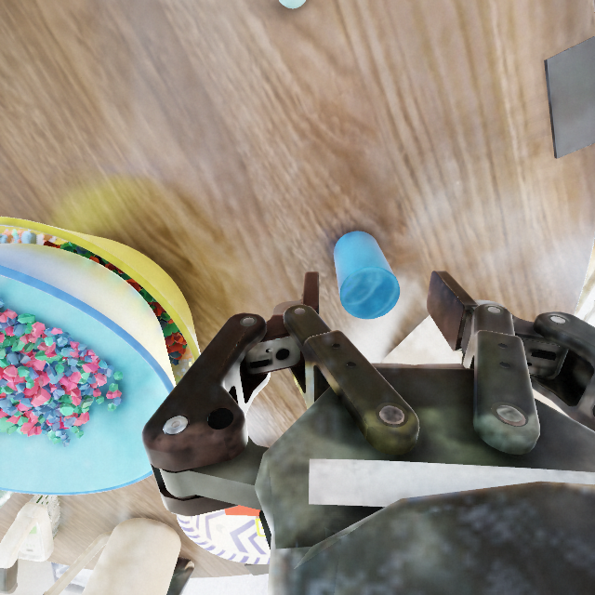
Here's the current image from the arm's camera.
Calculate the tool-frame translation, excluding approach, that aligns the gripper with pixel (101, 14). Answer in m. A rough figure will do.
0.14 meters to the left, then 0.12 meters up
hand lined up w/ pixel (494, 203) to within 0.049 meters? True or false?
False
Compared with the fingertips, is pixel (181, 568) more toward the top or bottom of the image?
Bottom
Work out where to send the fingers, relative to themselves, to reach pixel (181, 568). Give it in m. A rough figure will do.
0.18 meters to the left, then 0.40 meters down, then 0.04 meters forward
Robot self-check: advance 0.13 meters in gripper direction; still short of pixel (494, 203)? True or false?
False
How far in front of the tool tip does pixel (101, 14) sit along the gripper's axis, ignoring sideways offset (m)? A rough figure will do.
About 0.05 meters
